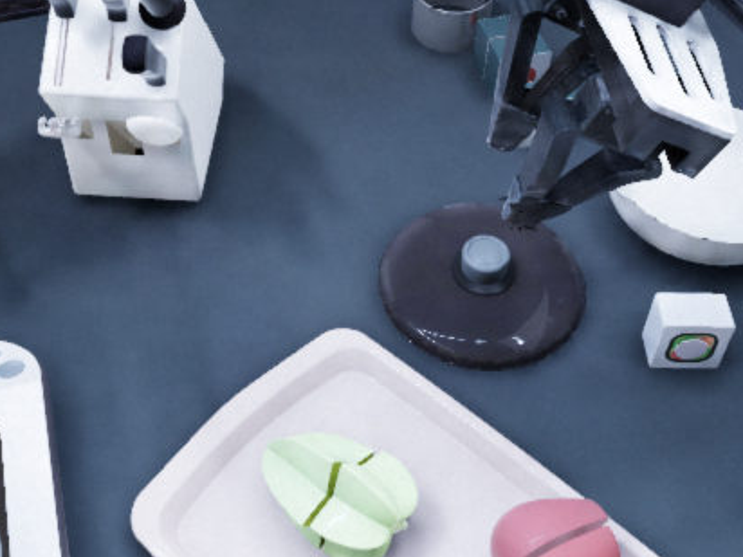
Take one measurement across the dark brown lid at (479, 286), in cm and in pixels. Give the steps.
Physical size ≈ 11.3 cm
Edges: (386, 248), (578, 327)
Apparent size = sqrt((578 - 386)^2 + (327 - 248)^2) = 208 px
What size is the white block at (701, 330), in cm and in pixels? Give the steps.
Physical size ≈ 4.6 cm
Edges: (644, 330), (733, 330)
Apparent size = 733 - 644 = 89 px
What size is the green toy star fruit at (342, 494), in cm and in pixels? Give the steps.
Physical size ≈ 7.1 cm
Edges: (268, 445), (398, 531)
Apparent size = sqrt((398 - 268)^2 + (531 - 445)^2) = 156 px
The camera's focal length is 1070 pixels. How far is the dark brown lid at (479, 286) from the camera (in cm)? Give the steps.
Distance = focal length * physical size / apparent size = 1070 * 11.3 / 208 = 58.1 cm
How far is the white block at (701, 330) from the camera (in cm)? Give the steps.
Distance = focal length * physical size / apparent size = 1070 * 4.6 / 89 = 55.3 cm
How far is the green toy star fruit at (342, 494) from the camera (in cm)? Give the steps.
Distance = focal length * physical size / apparent size = 1070 * 7.1 / 156 = 48.7 cm
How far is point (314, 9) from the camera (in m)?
0.766
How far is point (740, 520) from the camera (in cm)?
49.8
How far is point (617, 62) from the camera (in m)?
0.422
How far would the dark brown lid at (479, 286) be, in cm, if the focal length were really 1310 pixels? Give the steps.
Distance = focal length * physical size / apparent size = 1310 * 11.3 / 208 = 71.2 cm
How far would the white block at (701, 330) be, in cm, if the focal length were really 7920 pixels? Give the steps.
Distance = focal length * physical size / apparent size = 7920 * 4.6 / 89 = 409.3 cm
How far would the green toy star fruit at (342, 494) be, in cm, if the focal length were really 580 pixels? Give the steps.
Distance = focal length * physical size / apparent size = 580 * 7.1 / 156 = 26.4 cm
